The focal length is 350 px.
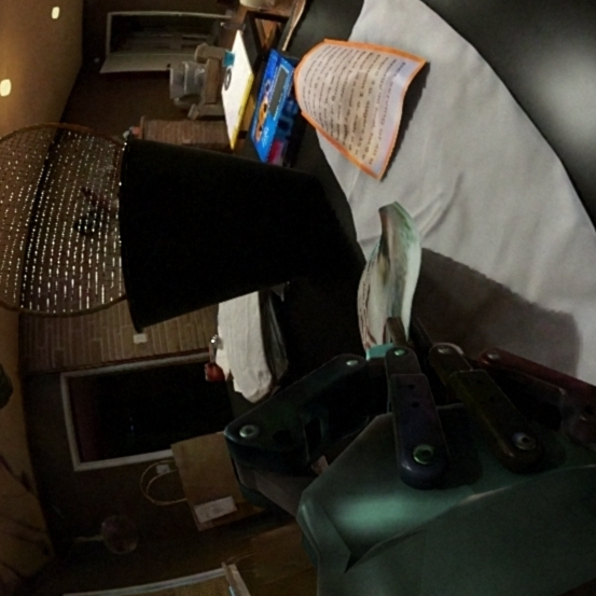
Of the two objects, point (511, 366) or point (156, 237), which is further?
point (156, 237)

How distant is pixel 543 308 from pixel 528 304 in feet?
0.045

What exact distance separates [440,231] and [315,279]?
276 mm

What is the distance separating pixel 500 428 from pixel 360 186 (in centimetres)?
35.9

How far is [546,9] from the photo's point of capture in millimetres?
142

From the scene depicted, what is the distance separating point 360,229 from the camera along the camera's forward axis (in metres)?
0.386

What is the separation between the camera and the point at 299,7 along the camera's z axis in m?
0.492

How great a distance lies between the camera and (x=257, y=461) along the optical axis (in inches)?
3.20

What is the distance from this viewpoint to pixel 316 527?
6.0 centimetres

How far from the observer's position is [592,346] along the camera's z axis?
15.0 centimetres

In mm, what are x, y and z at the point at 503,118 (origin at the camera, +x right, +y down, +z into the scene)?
(148, -138, 201)

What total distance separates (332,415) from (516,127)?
0.230 metres

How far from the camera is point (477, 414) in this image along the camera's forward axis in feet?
0.262

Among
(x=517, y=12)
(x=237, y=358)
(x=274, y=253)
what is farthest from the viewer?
(x=237, y=358)

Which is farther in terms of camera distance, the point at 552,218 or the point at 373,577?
the point at 552,218

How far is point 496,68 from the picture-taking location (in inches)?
7.88

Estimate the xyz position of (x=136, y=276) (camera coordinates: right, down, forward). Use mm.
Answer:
(-178, -25, 354)
